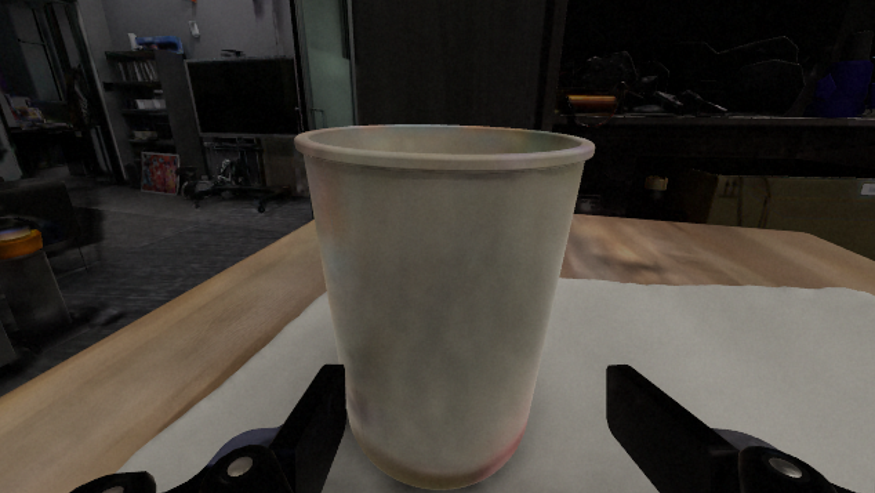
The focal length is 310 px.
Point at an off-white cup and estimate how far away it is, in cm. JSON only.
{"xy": [409, 271], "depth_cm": 7.8}
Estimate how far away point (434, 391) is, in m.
0.09
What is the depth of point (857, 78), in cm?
72.1
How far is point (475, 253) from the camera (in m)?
0.07
